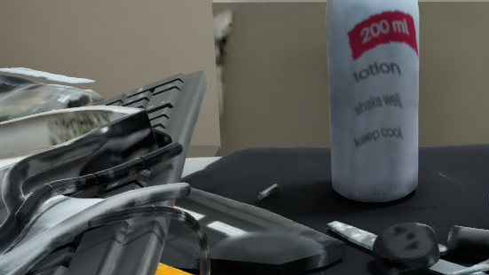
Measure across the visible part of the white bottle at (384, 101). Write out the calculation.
Actual size: about 4.6 cm
Edges: (329, 101), (418, 101)
Size in pixels = 418 - 329 = 89 px
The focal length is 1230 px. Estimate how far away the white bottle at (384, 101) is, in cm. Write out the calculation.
Distance from the camera = focal length * actual size / size in pixels = 1230 * 4.6 / 89 = 63.6 cm
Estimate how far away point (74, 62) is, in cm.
178.7
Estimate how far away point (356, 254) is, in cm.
59.7
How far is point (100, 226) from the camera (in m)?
0.475
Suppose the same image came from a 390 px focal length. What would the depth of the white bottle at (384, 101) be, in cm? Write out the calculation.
Distance from the camera = focal length * actual size / size in pixels = 390 * 4.6 / 89 = 20.2 cm
